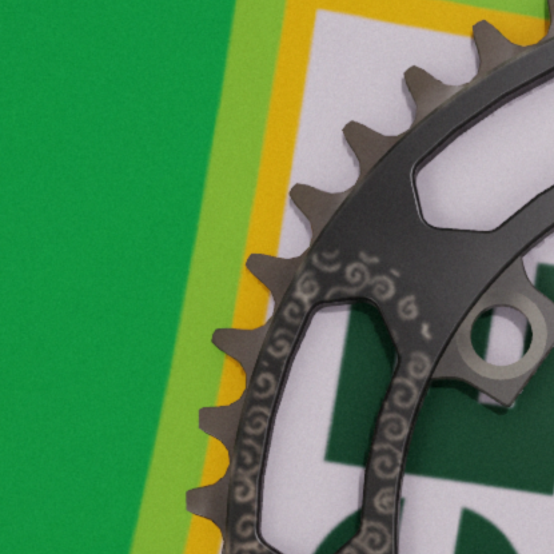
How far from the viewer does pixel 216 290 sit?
0.746 ft

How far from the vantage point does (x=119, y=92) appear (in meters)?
0.235

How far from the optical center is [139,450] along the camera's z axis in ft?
0.732

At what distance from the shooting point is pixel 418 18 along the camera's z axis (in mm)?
230

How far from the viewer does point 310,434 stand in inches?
8.71

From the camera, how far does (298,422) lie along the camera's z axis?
222mm

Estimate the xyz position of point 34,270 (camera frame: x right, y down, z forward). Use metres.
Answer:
(-0.036, -0.001, 0.231)

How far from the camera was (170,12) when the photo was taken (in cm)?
23.6

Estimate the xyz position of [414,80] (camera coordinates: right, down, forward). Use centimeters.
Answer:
(2.1, -2.9, 22.6)

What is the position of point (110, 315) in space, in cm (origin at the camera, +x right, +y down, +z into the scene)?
(-2.5, 0.6, 22.8)

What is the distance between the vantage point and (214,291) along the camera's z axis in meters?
0.227

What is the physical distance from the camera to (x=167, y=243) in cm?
23.0
